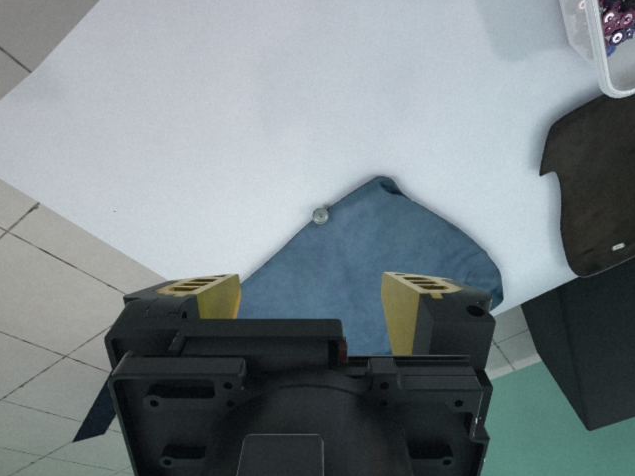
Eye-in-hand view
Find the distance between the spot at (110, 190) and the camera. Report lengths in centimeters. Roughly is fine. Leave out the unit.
38
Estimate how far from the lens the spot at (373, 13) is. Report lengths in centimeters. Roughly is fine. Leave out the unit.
31
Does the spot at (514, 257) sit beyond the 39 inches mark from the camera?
no
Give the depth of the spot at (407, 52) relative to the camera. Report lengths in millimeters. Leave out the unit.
336
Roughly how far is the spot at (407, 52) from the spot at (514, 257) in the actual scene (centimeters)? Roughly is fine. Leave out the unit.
36
